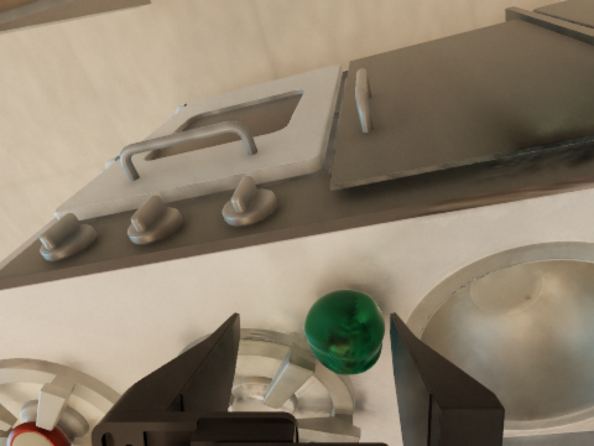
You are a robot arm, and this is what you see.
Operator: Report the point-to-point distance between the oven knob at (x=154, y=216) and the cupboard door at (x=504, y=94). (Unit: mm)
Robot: 272 mm
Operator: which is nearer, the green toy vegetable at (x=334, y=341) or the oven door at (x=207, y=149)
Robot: The green toy vegetable
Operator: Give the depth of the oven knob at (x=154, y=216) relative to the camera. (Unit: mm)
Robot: 295 mm
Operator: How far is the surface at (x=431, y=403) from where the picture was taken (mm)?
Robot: 134 mm
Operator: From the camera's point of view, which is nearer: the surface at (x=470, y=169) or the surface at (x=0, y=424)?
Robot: The surface at (x=470, y=169)
